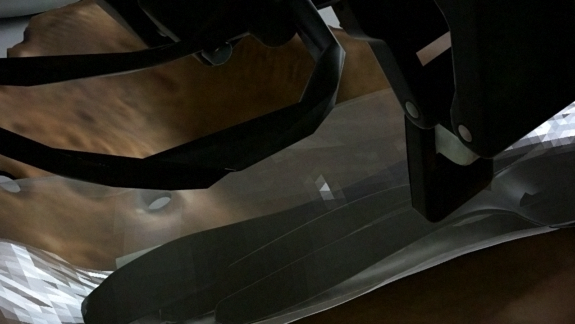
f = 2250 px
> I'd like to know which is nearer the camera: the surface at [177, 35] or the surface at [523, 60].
the surface at [177, 35]
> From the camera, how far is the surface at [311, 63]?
65.1 cm
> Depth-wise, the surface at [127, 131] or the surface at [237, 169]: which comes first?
the surface at [237, 169]
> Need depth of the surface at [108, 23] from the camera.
66.3 cm
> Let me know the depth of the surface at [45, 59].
35.9 cm
